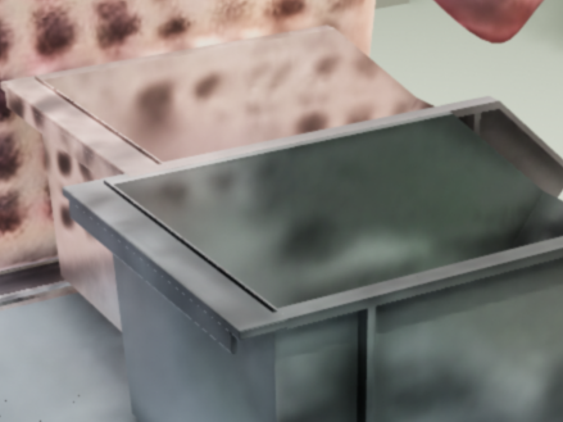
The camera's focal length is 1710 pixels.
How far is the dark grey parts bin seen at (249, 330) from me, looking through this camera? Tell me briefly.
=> Roughly 442 millimeters from the viewpoint.
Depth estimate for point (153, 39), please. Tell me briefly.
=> 683 millimeters or so.
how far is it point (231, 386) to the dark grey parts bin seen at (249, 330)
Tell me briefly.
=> approx 50 millimeters
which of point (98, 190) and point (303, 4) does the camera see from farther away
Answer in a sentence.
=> I think point (303, 4).
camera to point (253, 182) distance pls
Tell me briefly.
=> Somewhere near 569 millimeters.
